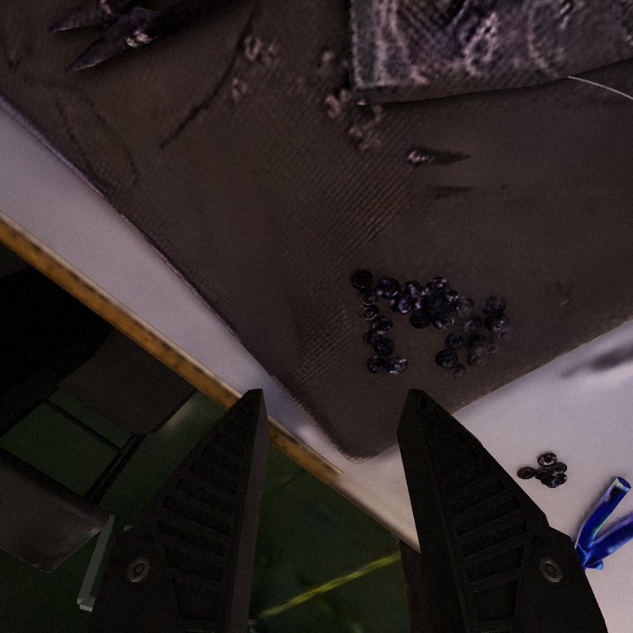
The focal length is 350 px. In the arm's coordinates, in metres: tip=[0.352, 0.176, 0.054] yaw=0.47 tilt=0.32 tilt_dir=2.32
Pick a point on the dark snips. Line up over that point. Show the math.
Dark snips: at (179, 15)
Spot straight below the gripper: (339, 330)
Gap right in the image ~ -0.058 m
Gap up in the image ~ 0.122 m
Image right, in the arm's axes = (cos(yaw), sin(yaw)) = (cos(0.47), sin(0.47)) = (0.892, 0.453)
Image up, in the arm's axes = (-sin(yaw), cos(yaw)) = (-0.453, 0.892)
Move = gap right * image right + gap up * image up = -0.058 * (0.892, 0.453) + 0.122 * (-0.453, 0.892) = (-0.107, 0.083) m
New position = tip + move = (0.352, 0.176) + (-0.107, 0.083) = (0.245, 0.259) m
Distance to move = sqrt((-0.107)**2 + 0.083**2) = 0.135 m
Lined up before the move (within 0.02 m)? 0.135 >= 0.02, so no
